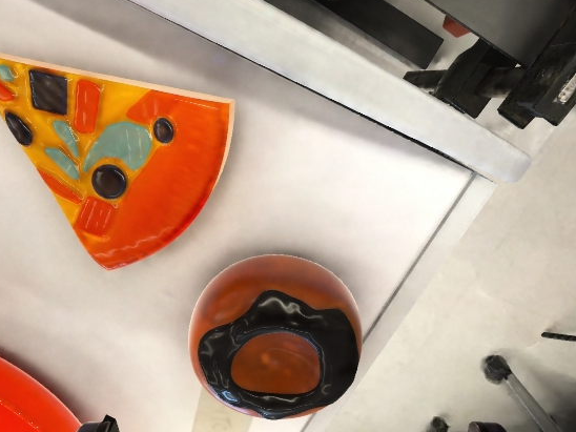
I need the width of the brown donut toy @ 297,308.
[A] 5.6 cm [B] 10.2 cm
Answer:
A
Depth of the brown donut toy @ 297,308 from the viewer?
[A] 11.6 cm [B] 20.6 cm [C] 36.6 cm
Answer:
A
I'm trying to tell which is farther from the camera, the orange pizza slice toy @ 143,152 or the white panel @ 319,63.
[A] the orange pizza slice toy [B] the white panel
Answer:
A
